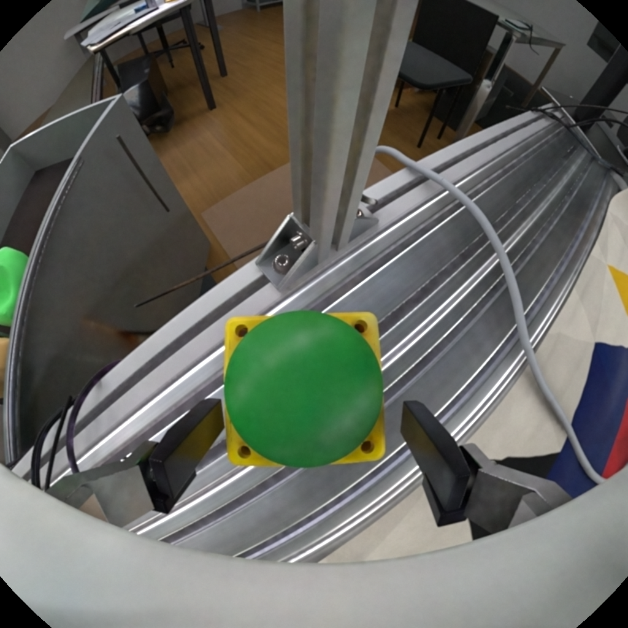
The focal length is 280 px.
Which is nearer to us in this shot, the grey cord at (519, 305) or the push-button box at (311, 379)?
The push-button box
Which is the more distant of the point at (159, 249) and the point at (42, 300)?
The point at (159, 249)
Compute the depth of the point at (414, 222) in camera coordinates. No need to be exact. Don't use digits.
Nine inches
